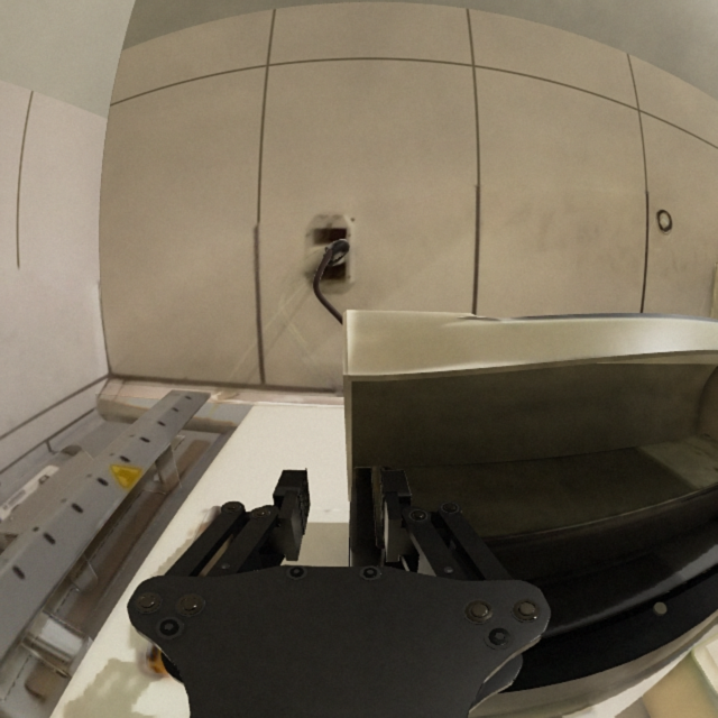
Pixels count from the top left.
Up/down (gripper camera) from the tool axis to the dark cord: up
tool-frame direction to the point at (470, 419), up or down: down
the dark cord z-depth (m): 0.451
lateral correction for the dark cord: left
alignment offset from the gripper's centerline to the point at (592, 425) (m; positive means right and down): 0.202, 0.040
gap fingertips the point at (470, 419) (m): 0.150
